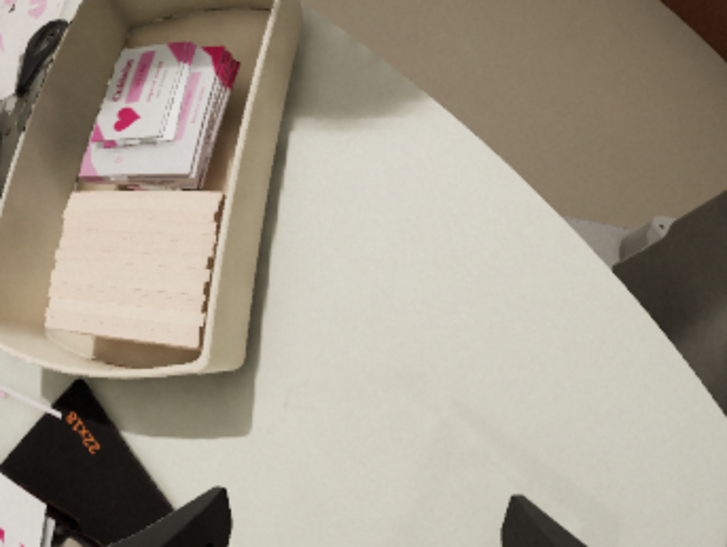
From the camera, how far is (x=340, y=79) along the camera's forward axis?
277mm

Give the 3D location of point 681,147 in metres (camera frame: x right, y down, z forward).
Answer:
(0.905, -0.385, 1.080)

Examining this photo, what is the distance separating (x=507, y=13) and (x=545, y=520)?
1.44m

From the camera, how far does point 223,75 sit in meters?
0.23

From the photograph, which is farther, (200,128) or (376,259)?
(376,259)

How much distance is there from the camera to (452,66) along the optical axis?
1.14 metres

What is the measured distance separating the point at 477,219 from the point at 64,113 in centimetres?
26.1

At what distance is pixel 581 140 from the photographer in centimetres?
108.4

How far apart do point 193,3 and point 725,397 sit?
18.64 inches

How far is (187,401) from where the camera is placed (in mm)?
234

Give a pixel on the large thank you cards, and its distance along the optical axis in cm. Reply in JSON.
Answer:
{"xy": [198, 132], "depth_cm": 21.9}

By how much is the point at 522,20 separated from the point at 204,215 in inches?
52.92

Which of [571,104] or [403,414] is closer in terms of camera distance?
[403,414]

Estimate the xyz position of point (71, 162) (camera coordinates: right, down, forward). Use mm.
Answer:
(-187, -76, 252)

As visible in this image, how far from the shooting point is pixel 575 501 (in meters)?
0.21

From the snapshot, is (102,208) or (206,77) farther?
(206,77)

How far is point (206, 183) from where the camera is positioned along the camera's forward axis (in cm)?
25.5

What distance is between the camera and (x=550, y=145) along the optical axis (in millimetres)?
1082
